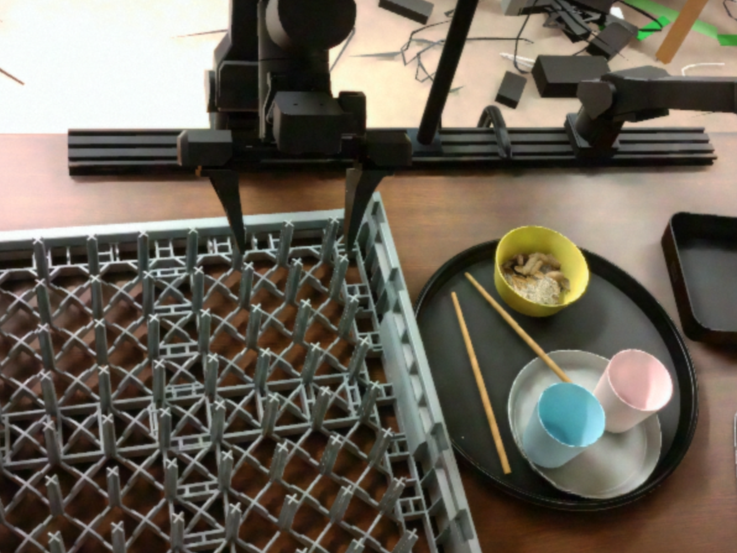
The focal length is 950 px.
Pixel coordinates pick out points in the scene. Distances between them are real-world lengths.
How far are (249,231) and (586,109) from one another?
1.572ft

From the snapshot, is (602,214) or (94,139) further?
(602,214)

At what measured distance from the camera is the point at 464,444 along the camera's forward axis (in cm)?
105.7

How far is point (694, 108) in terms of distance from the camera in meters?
1.101

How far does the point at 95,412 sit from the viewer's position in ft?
3.230

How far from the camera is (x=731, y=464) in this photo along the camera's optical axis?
1112 mm

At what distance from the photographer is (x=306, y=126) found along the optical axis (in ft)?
2.307

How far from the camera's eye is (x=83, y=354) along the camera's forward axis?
40.91 inches

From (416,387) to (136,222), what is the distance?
15.66 inches

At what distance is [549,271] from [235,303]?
0.400 meters

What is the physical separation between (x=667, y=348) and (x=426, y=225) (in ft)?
1.126

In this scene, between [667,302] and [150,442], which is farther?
[667,302]

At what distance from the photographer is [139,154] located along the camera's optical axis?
1177 mm

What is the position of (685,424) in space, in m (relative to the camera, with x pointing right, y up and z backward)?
(0.376, -0.176, -1.109)

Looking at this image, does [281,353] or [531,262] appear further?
[531,262]

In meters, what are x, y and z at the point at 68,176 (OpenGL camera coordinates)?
(-0.363, 0.121, -1.164)

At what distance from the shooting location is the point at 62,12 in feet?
7.639
